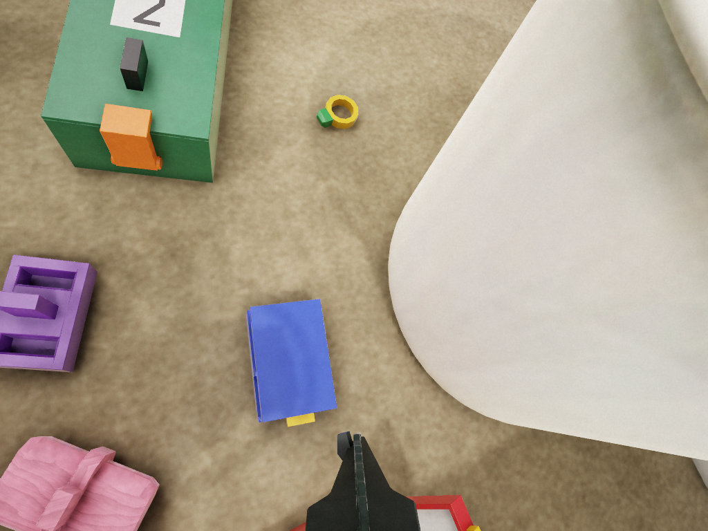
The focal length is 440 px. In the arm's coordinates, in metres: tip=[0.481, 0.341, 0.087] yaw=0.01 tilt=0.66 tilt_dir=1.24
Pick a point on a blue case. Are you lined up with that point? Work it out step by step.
Blue case: pixel (295, 376)
Where the gripper would land if lowered straight down: (298, 424)
Error right in the picture ≈ -0.008 m
Error up in the picture ≈ 0.027 m
Picture right, in the arm's axes = (cos(yaw), sin(yaw)) = (cos(0.01), sin(0.01)) = (1.000, 0.010)
Picture up, in the arm's axes = (-sin(yaw), cos(yaw)) = (-0.010, 1.000)
Move = error right * picture right + error up * picture up = -0.008 * (1.000, 0.010) + 0.027 * (-0.010, 1.000) = (-0.008, 0.027) m
Target = tip + move = (0.481, 0.341) + (-0.008, 0.027) = (0.473, 0.368) m
Length of the move = sqrt((-0.008)^2 + 0.027^2) = 0.028 m
Lined up (within 0.02 m)? 0.028 >= 0.02, so no
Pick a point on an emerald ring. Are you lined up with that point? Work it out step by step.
Emerald ring: pixel (324, 113)
Where the gripper would land if lowered straight down: (298, 424)
Error right in the picture ≈ 0.010 m
Error up in the picture ≈ 0.228 m
Picture right, in the arm's axes = (cos(yaw), sin(yaw)) = (cos(0.01), sin(0.01)) = (1.000, 0.010)
Picture up, in the arm's axes = (-sin(yaw), cos(yaw)) = (-0.010, 1.000)
Move = error right * picture right + error up * picture up = 0.010 * (1.000, 0.010) + 0.228 * (-0.010, 1.000) = (0.008, 0.228) m
Target = tip + move = (0.481, 0.341) + (0.008, 0.228) = (0.489, 0.569) m
Length of the move = sqrt(0.008^2 + 0.228^2) = 0.228 m
Lined up (within 0.02 m)? 0.228 >= 0.02, so no
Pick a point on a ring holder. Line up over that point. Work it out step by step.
Ring holder: pixel (40, 343)
Where the gripper would land if lowered straight down: (298, 424)
Error right in the picture ≈ -0.153 m
Error up in the picture ≈ 0.046 m
Picture right, in the arm's axes = (cos(yaw), sin(yaw)) = (cos(0.01), sin(0.01)) = (1.000, 0.010)
Picture up, in the arm's axes = (-sin(yaw), cos(yaw)) = (-0.010, 1.000)
Move = error right * picture right + error up * picture up = -0.153 * (1.000, 0.010) + 0.046 * (-0.010, 1.000) = (-0.153, 0.044) m
Target = tip + move = (0.481, 0.341) + (-0.153, 0.044) = (0.328, 0.385) m
Length of the move = sqrt((-0.153)^2 + 0.044^2) = 0.159 m
Lined up already (within 0.02 m)? 0.159 >= 0.02, so no
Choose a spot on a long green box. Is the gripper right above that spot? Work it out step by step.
Long green box: pixel (136, 91)
Where the gripper would land if lowered straight down: (298, 424)
Error right in the picture ≈ -0.110 m
Error up in the picture ≈ 0.187 m
Picture right, in the arm's axes = (cos(yaw), sin(yaw)) = (cos(0.01), sin(0.01)) = (1.000, 0.010)
Picture up, in the arm's axes = (-sin(yaw), cos(yaw)) = (-0.010, 1.000)
Move = error right * picture right + error up * picture up = -0.110 * (1.000, 0.010) + 0.187 * (-0.010, 1.000) = (-0.112, 0.186) m
Target = tip + move = (0.481, 0.341) + (-0.112, 0.186) = (0.369, 0.527) m
Length of the move = sqrt((-0.112)^2 + 0.186^2) = 0.217 m
Lined up (within 0.02 m)? 0.217 >= 0.02, so no
